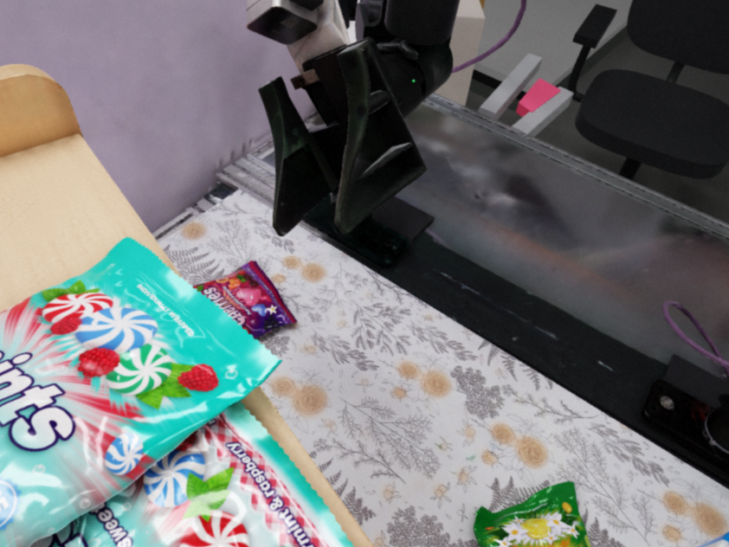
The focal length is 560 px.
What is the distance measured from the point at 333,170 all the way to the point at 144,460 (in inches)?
12.16

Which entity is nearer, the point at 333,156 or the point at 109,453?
the point at 109,453

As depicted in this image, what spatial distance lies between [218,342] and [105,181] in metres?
0.17

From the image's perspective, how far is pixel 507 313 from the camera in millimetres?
862

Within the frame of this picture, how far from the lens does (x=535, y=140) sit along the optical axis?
46.37 inches

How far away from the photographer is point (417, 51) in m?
0.46

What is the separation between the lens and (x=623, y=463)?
716mm

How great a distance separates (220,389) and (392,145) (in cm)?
23.7

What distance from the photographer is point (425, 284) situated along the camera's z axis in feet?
2.92

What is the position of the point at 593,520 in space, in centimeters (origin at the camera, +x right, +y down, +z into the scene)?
(27.0, 29.1, 66.8)

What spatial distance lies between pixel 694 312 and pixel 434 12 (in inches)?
28.34

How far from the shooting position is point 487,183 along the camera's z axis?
1.07m

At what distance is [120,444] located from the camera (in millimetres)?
216

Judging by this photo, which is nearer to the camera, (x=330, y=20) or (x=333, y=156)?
(x=330, y=20)

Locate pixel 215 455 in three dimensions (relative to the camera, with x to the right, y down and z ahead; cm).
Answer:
(-6.2, 7.5, 23.4)

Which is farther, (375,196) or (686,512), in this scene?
(686,512)

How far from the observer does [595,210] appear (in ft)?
3.41

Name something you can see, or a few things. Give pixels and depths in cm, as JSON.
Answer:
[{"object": "teal candy bag", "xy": [78, 402], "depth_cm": 22.3}]
